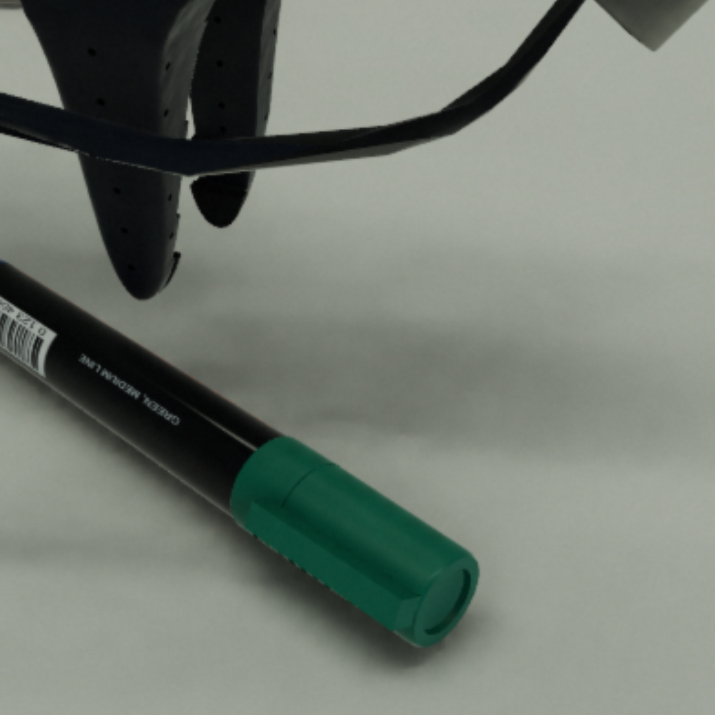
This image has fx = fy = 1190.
Point column 599, row 582 closer than point column 341, row 418? Answer: Yes
What distance separates the marker at column 188, row 435 from point column 599, row 582? Answer: ~0.075 m
Let me know the depth of the marker at column 188, row 435. Answer: ~0.206 m
I want the depth gap: how far behind point column 11, row 374 is point column 537, row 95? Answer: ~0.179 m
whats closer to the camera point column 387, row 467 or point column 433, row 675 Answer: Point column 433, row 675
